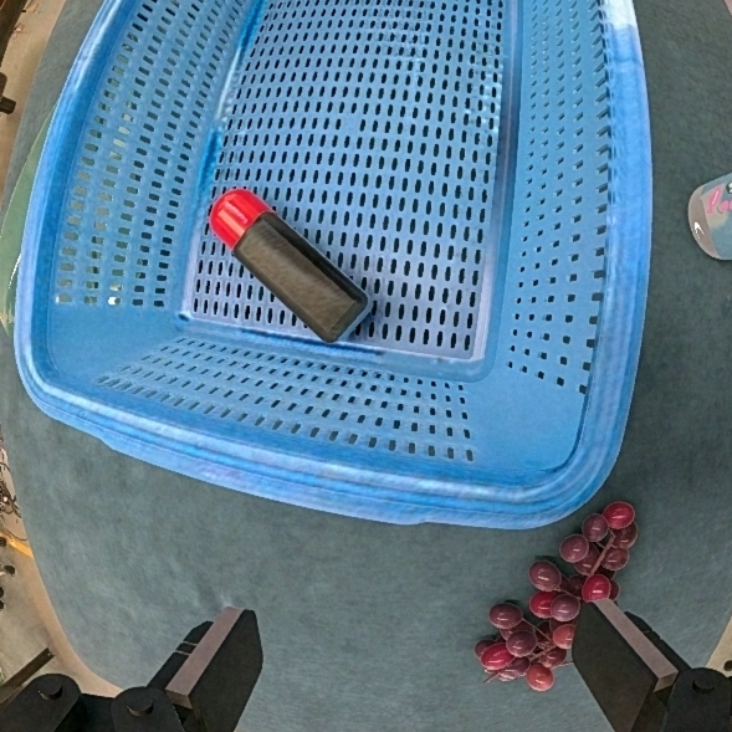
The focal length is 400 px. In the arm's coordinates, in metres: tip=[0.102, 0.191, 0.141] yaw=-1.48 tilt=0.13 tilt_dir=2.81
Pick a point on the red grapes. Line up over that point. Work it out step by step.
Red grapes: pixel (500, 658)
Where the gripper would land: (420, 464)
Offset right in the picture: about 0.057 m
Offset up in the picture: about -0.135 m
Picture right, in the arm's axes = (cos(yaw), sin(yaw)) = (cos(-1.48), sin(-1.48)) = (0.091, -0.996)
Picture up, in the arm's axes = (-sin(yaw), cos(yaw)) = (0.996, 0.091)
Move = offset right * picture right + offset up * picture up = 0.057 * (0.091, -0.996) + (-0.135) * (0.996, 0.091) = (-0.129, -0.069) m
New position = tip + move = (0.102, 0.191) + (-0.129, -0.069) = (-0.027, 0.122) m
Length of the move = sqrt((-0.129)^2 + (-0.069)^2) = 0.146 m
Lined up already (within 0.02 m)? 0.146 >= 0.02, so no
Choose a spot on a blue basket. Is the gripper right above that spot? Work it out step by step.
Blue basket: pixel (549, 460)
Where the gripper would land: (420, 464)
Offset right in the picture: about 0.044 m
Offset up in the picture: about 0.035 m
Picture right, in the arm's axes = (cos(yaw), sin(yaw)) = (cos(-1.48), sin(-1.48)) = (0.091, -0.996)
Picture up, in the arm's axes = (-sin(yaw), cos(yaw)) = (0.996, 0.091)
Move = offset right * picture right + offset up * picture up = 0.044 * (0.091, -0.996) + 0.035 * (0.996, 0.091) = (0.039, -0.041) m
New position = tip + move = (0.102, 0.191) + (0.039, -0.041) = (0.141, 0.150) m
Length of the move = sqrt(0.039^2 + (-0.041)^2) = 0.057 m
Lined up (within 0.02 m)? 0.057 >= 0.02, so no
